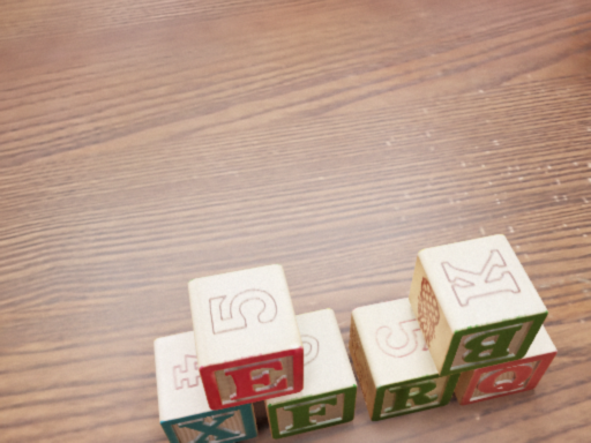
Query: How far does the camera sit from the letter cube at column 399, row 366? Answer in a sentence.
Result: The depth of the letter cube at column 399, row 366 is 197 mm.
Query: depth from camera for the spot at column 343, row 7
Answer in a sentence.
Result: The scene depth at the spot at column 343, row 7 is 396 mm.
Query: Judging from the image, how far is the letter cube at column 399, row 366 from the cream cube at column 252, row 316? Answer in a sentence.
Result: The Euclidean distance from the letter cube at column 399, row 366 to the cream cube at column 252, row 316 measures 55 mm.
